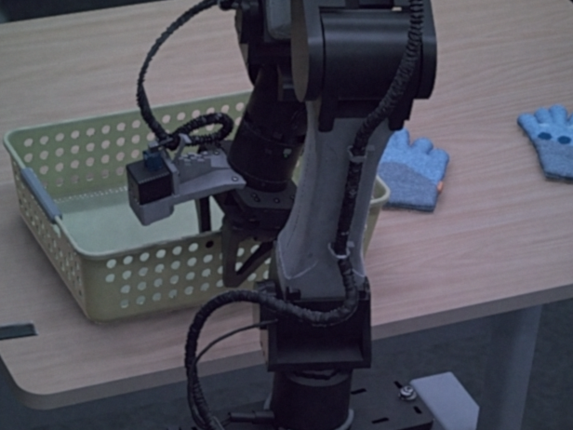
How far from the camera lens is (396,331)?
2.005m

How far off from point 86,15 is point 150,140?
331mm

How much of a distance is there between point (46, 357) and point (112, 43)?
53.9 cm

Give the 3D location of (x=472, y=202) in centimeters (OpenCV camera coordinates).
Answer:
(17.5, -1.2, 216.7)

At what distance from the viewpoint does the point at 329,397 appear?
1784 mm

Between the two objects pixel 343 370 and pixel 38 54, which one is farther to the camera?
pixel 38 54

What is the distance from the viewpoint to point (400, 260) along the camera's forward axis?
2076 millimetres

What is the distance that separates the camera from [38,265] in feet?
6.634

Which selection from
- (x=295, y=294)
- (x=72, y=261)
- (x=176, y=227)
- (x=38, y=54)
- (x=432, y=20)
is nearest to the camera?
(x=432, y=20)

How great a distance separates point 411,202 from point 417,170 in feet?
0.162

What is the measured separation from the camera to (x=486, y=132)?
2.276m

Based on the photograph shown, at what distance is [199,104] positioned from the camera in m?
2.124

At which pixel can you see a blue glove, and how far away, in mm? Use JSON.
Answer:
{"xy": [553, 130], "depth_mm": 2263}

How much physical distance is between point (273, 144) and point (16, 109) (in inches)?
17.60

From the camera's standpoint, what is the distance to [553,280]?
2.069m

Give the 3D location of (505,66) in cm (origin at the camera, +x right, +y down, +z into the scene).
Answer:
(22.8, -15.4, 239.1)

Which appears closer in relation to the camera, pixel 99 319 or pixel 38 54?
pixel 99 319

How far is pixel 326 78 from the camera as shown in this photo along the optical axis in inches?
61.75
